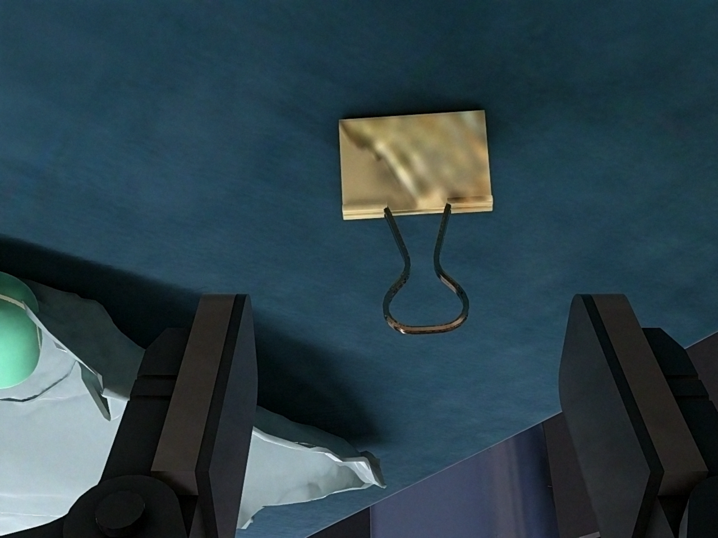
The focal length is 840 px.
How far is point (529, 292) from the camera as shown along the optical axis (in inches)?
9.90

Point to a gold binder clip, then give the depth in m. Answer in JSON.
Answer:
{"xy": [411, 167], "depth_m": 0.180}

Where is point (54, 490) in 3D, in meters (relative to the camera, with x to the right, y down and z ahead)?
(-0.131, 0.095, 0.359)

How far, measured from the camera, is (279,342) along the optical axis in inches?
10.90

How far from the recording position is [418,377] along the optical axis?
302mm

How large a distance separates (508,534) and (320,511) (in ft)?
0.693

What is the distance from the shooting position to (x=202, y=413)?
102 mm

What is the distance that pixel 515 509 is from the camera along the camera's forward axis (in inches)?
23.88

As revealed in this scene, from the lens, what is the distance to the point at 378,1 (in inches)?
6.25

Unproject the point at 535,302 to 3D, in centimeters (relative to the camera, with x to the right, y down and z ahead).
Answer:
(5.4, 1.0, 25.7)

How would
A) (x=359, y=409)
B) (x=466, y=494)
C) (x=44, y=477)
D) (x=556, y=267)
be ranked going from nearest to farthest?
(x=556, y=267)
(x=359, y=409)
(x=44, y=477)
(x=466, y=494)

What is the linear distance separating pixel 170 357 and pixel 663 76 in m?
0.121

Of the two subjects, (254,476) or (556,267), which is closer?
(556,267)

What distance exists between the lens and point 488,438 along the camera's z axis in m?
0.355

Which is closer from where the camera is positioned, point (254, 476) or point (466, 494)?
point (254, 476)

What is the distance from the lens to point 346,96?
0.590ft

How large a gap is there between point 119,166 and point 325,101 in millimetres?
54

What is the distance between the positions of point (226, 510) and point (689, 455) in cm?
5.7
